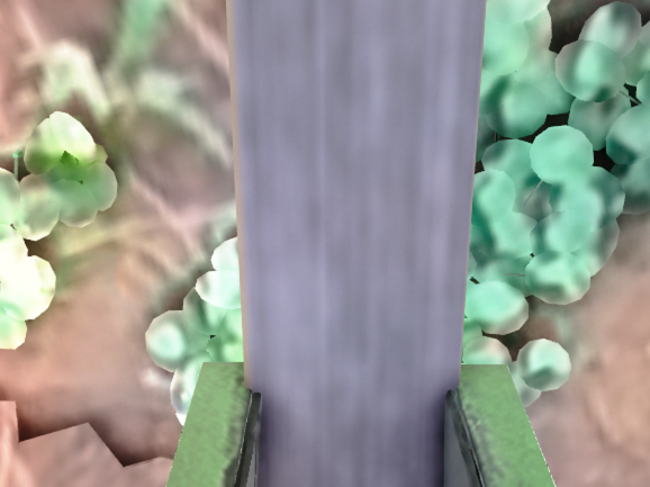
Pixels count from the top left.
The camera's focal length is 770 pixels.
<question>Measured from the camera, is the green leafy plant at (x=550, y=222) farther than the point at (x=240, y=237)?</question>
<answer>yes</answer>
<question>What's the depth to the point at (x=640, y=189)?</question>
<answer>19.5 cm</answer>
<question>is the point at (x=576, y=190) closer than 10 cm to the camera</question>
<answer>no</answer>
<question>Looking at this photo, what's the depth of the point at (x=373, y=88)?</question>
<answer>8.1 cm</answer>
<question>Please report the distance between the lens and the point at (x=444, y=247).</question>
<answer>8.7 cm</answer>
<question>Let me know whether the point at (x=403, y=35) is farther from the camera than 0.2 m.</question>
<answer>no</answer>
